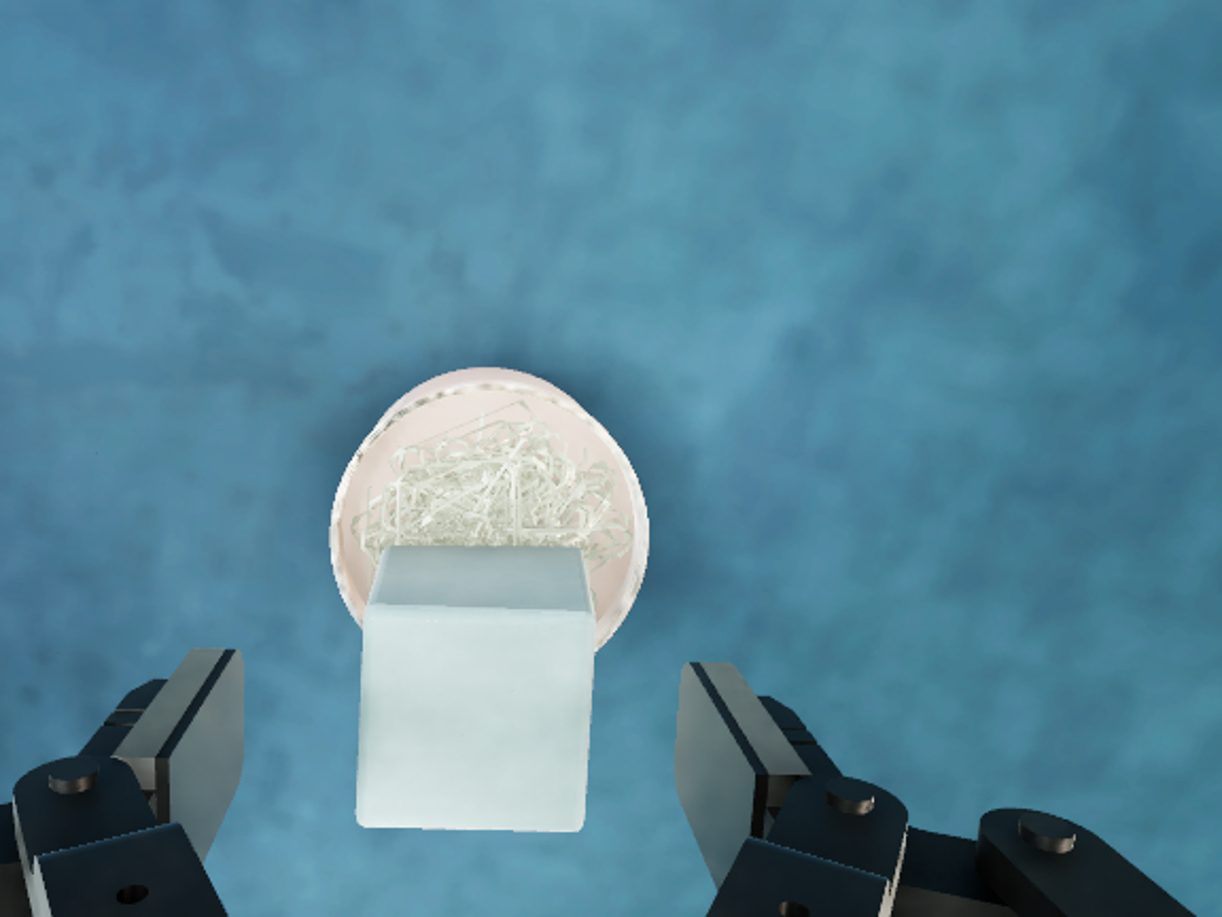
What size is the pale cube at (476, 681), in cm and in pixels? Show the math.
Physical size ≈ 4.8 cm
Edge pixels: (473, 829), (480, 545)
Size in pixels = √((480 - 473)² + (829 - 545)²) = 284 px
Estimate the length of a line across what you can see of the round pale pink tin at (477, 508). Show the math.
Physical size ≈ 5.6 cm
Edge pixels: (344, 494), (640, 526)
Size in pixels = √((640 - 344)² + (526 - 494)²) = 298 px
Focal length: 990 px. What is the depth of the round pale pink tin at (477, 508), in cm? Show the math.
Depth = focal length · physical size / size in pixels = 990 · 5.6 / 298 = 18.6 cm
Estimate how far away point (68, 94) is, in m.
0.206
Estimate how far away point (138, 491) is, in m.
0.222
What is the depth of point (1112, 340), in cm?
21.7
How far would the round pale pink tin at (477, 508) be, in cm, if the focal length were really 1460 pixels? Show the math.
Depth = focal length · physical size / size in pixels = 1460 · 5.6 / 298 = 27.4 cm
